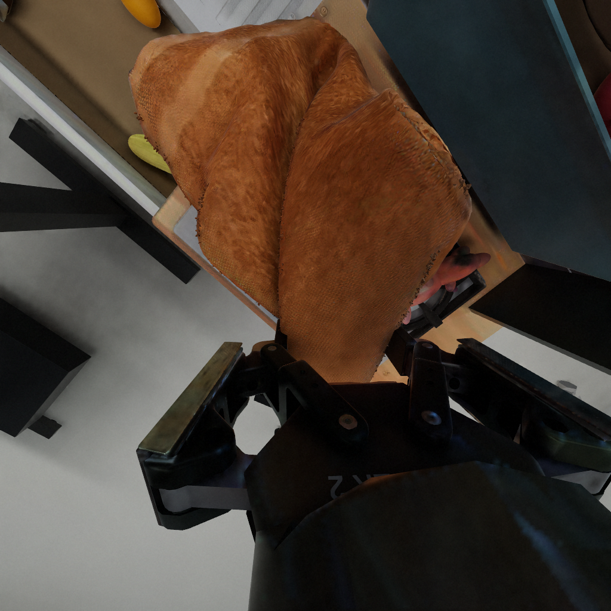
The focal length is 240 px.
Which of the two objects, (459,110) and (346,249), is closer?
(346,249)

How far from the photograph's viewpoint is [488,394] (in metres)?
0.111

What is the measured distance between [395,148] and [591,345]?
0.774 feet

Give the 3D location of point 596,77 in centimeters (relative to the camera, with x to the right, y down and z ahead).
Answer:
(15.5, -12.1, 12.7)

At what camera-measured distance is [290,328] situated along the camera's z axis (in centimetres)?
13.2

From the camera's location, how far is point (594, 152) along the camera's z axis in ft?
0.363

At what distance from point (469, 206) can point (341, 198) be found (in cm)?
5.0

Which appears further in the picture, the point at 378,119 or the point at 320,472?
the point at 378,119

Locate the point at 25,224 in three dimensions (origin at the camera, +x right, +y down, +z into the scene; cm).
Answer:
(-56.8, -16.5, 48.6)

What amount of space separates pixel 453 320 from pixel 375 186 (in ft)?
0.930

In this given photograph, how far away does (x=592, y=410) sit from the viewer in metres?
0.077

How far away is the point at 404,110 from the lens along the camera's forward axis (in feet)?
0.263

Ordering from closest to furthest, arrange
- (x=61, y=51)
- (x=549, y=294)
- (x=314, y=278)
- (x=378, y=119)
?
1. (x=378, y=119)
2. (x=314, y=278)
3. (x=549, y=294)
4. (x=61, y=51)

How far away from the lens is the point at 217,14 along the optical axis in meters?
0.205

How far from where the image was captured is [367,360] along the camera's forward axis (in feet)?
0.516

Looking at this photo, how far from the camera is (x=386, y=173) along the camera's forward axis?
0.088 metres

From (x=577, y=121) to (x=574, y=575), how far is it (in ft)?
0.546
